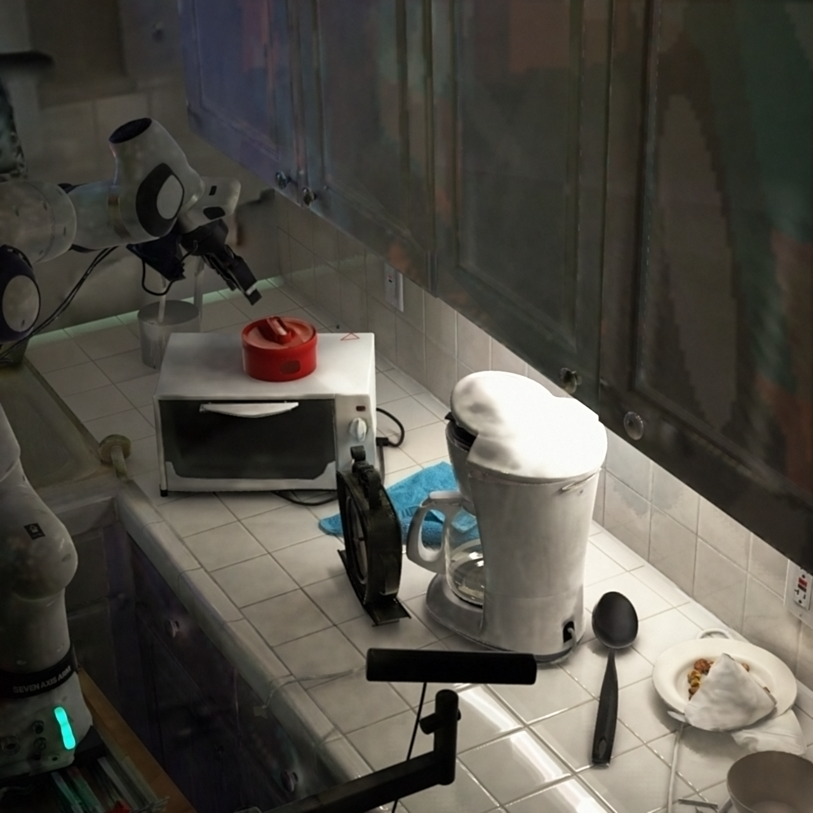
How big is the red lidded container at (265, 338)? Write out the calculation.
True span ~ 11.9 cm
Edges: (242, 349), (316, 349)
Span in pixels = 316 - 242 = 74 px
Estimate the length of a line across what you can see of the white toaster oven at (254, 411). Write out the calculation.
True span ~ 35.5 cm
Edges: (154, 415), (375, 408)
Span in pixels = sqrt((375 - 154)**2 + (415 - 408)**2) = 221 px
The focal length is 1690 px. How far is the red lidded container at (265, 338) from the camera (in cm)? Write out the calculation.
Distance from the camera = focal length * true span / span in pixels = 1690 * 11.9 / 74 = 271.8 cm
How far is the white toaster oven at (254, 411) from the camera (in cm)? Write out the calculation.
Distance from the camera = focal length * true span / span in pixels = 1690 * 35.5 / 221 = 271.5 cm
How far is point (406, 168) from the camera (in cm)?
227.5
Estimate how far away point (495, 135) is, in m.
2.049
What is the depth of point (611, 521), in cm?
263.2
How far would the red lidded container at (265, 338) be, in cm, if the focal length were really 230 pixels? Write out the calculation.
Distance from the camera = focal length * true span / span in pixels = 230 * 11.9 / 74 = 37.0 cm
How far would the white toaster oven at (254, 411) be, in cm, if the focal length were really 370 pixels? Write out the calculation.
Distance from the camera = focal length * true span / span in pixels = 370 * 35.5 / 221 = 59.4 cm
